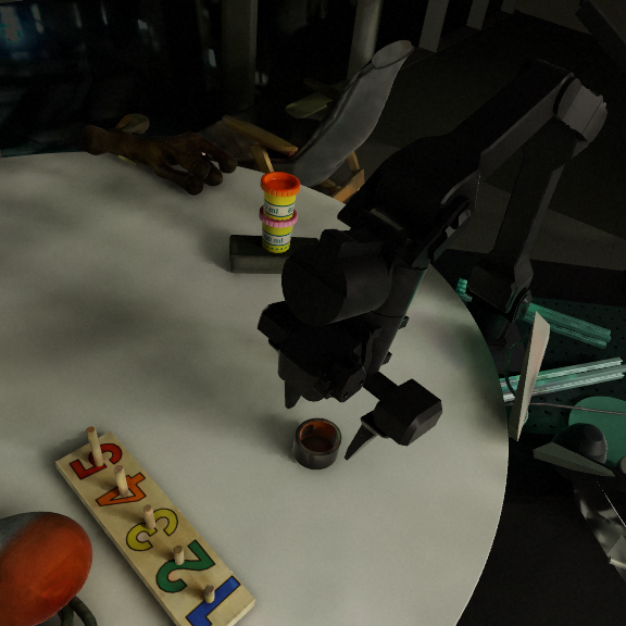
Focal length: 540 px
Could you tell me the width of the tape roll (meters)? Digits only.
0.047
Which is closer: the tape roll, the chair?
tape roll
Seen from the camera, which is farther off, the wooden peg board or the yellow container at column 279, row 203?
yellow container
